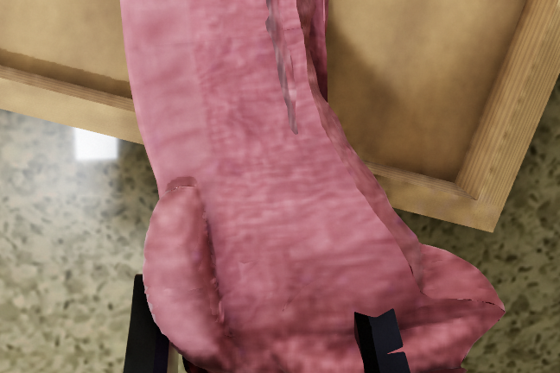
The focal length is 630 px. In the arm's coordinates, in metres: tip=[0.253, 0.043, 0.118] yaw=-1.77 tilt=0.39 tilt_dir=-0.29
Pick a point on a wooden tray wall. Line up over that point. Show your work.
Wooden tray wall: pixel (502, 143)
Going straight down, the gripper lands at: (238, 184)
Gap right in the image ≈ 0.071 m
Gap up in the image ≈ 0.019 m
Image right, in the arm's axes = (cos(yaw), sin(yaw)) = (cos(-1.77), sin(-1.77)) = (-0.198, -0.980)
Image up, in the arm's axes = (-sin(yaw), cos(yaw)) = (0.980, -0.198)
Move = gap right × image right + gap up × image up = 0.071 × (-0.198, -0.980) + 0.019 × (0.980, -0.198) = (0.005, -0.073) m
Target = tip + move = (0.253, 0.043) + (0.005, -0.073) = (0.258, -0.030) m
Distance to move = √(0.005² + (-0.073)²) = 0.073 m
Lined up already (within 0.02 m)? 0.073 ≥ 0.02, so no
